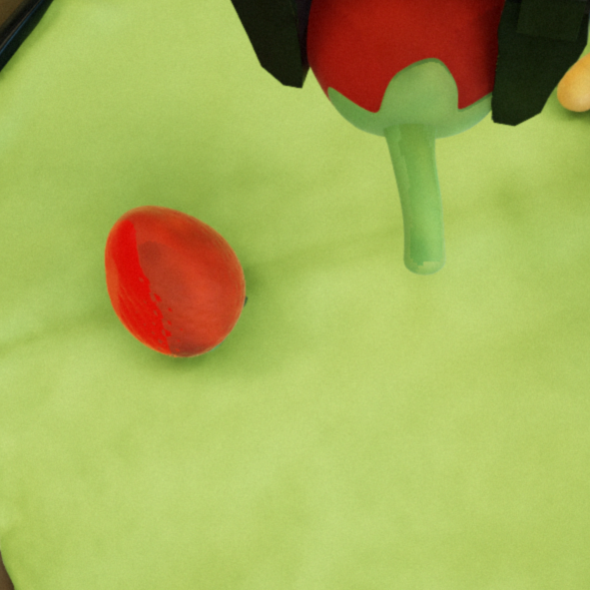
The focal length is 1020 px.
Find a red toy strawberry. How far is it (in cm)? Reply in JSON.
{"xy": [194, 278], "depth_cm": 26.6}
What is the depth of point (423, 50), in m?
0.226
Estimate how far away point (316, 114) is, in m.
0.331
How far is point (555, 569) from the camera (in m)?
0.259
